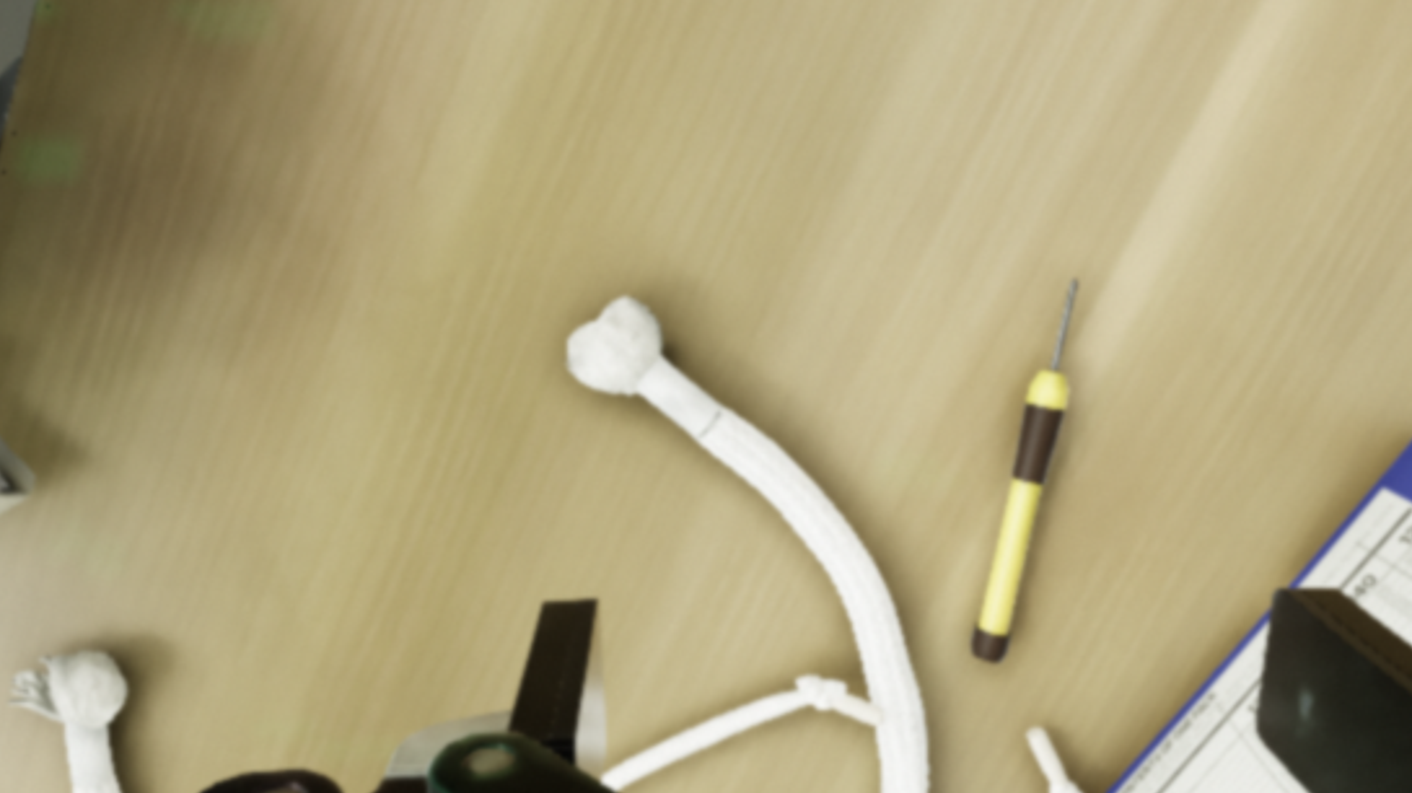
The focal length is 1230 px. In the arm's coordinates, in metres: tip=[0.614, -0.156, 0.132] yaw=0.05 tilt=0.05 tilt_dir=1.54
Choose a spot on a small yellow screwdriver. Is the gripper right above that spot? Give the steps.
Small yellow screwdriver: at (1042, 387)
Going straight down, the gripper lands at: (790, 387)
Offset right in the image ≈ 0.067 m
Offset up in the image ≈ 0.000 m
Image right, in the arm's axes = (cos(yaw), sin(yaw)) = (cos(0.05), sin(0.05)) = (0.999, 0.050)
Image up, in the arm's axes = (-sin(yaw), cos(yaw)) = (-0.050, 0.999)
Move = offset right × image right + offset up × image up = 0.067 × (0.999, 0.050) + 0.000 × (-0.050, 0.999) = (0.067, 0.003) m
Target = tip + move = (0.614, -0.156) + (0.067, 0.003) = (0.681, -0.153) m
Distance to move = √(0.067² + 0.003²) = 0.067 m
Lined up (within 0.02 m)? 0.067 ≥ 0.02, so no
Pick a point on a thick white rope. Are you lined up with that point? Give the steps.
Thick white rope: at (636, 345)
Going straight down, the gripper lands at: (790, 387)
Offset right in the image ≈ -0.041 m
Offset up in the image ≈ 0.015 m
Image right, in the arm's axes = (cos(yaw), sin(yaw)) = (cos(0.05), sin(0.05)) = (0.999, 0.050)
Image up, in the arm's axes = (-sin(yaw), cos(yaw)) = (-0.050, 0.999)
Move = offset right × image right + offset up × image up = -0.041 × (0.999, 0.050) + 0.015 × (-0.050, 0.999) = (-0.042, 0.013) m
Target = tip + move = (0.614, -0.156) + (-0.042, 0.013) = (0.572, -0.143) m
Distance to move = √((-0.042)² + 0.013²) = 0.044 m
Lined up (within 0.02 m)? 0.044 ≥ 0.02, so no
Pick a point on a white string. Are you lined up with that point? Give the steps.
White string: at (848, 706)
Going straight down, the gripper lands at: (790, 387)
Offset right in the image ≈ 0.016 m
Offset up in the image ≈ -0.090 m
Image right, in the arm's axes = (cos(yaw), sin(yaw)) = (cos(0.05), sin(0.05)) = (0.999, 0.050)
Image up, in the arm's axes = (-sin(yaw), cos(yaw)) = (-0.050, 0.999)
Move = offset right × image right + offset up × image up = 0.016 × (0.999, 0.050) + (-0.090) × (-0.050, 0.999) = (0.020, -0.089) m
Target = tip + move = (0.614, -0.156) + (0.020, -0.089) = (0.634, -0.245) m
Distance to move = √(0.020² + (-0.089)²) = 0.091 m
Lined up (within 0.02 m)? 0.091 ≥ 0.02, so no
